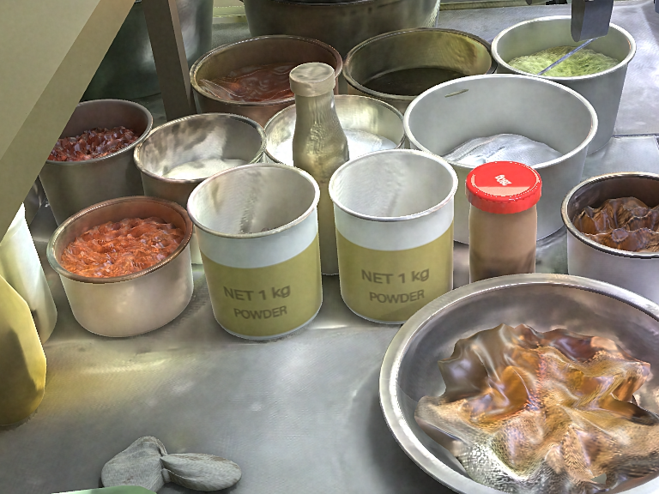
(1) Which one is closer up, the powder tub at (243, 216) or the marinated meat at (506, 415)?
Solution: The marinated meat.
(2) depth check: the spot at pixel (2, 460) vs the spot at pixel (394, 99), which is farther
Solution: The spot at pixel (394, 99).
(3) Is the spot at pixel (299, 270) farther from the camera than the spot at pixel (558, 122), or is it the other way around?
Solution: The spot at pixel (558, 122).
